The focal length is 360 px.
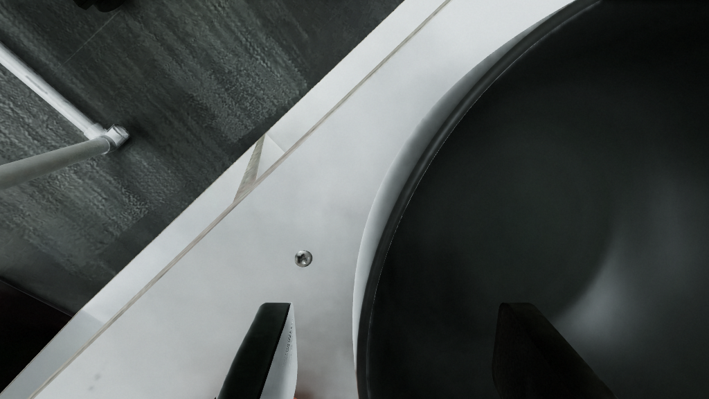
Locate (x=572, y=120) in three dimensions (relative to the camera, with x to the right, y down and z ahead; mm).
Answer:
(90, -32, 146)

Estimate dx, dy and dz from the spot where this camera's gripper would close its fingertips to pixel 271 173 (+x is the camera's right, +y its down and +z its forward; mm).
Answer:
(-40, -41, 45)

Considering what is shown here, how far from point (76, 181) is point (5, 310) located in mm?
329

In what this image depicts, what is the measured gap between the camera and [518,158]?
0.484ft

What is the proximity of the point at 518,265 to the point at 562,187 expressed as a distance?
0.039 m

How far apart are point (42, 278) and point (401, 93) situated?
3.752 ft

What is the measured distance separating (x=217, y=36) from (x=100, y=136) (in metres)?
0.352

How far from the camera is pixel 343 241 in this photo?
143 mm

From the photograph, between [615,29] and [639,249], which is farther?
[639,249]

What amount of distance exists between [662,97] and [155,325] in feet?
0.680

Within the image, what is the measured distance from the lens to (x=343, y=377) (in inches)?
6.27

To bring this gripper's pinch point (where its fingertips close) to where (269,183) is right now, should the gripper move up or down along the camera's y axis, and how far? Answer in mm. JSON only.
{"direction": "up", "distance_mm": 37}

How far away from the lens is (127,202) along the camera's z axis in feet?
2.960

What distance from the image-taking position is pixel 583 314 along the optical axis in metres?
0.170

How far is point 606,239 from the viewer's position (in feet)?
0.547

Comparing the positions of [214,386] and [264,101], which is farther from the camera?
[264,101]

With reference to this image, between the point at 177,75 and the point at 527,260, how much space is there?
91.8 centimetres

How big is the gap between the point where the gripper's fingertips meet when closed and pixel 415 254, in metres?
0.064

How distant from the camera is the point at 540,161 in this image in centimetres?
15.0

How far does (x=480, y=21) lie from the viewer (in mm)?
133

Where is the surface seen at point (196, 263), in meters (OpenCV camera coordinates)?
(-0.059, 0.024, 0.132)

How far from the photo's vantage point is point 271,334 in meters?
0.067

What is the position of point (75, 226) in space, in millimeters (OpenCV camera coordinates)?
(-698, 67, 890)

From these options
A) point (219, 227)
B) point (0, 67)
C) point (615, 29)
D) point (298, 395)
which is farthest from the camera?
point (0, 67)

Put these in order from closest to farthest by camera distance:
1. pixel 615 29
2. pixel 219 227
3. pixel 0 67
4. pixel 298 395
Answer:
pixel 615 29, pixel 219 227, pixel 298 395, pixel 0 67

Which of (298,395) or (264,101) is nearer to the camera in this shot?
(298,395)

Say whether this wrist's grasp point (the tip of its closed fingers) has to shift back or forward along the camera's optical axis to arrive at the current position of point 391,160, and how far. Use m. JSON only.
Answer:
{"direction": "forward", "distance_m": 0.054}
